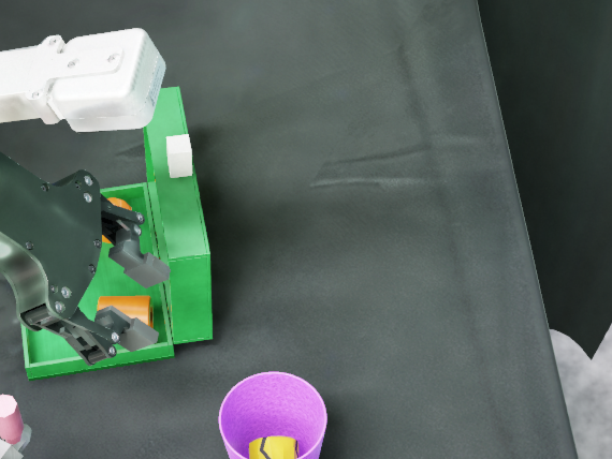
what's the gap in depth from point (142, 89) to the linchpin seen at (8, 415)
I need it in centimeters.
16.7
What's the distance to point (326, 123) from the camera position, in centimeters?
119.4
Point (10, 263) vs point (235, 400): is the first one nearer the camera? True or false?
true
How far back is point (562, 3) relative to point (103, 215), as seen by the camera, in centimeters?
67.9
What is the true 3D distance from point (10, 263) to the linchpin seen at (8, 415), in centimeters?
9.9
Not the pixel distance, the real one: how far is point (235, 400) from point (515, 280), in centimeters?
23.8
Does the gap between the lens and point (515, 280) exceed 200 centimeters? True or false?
false
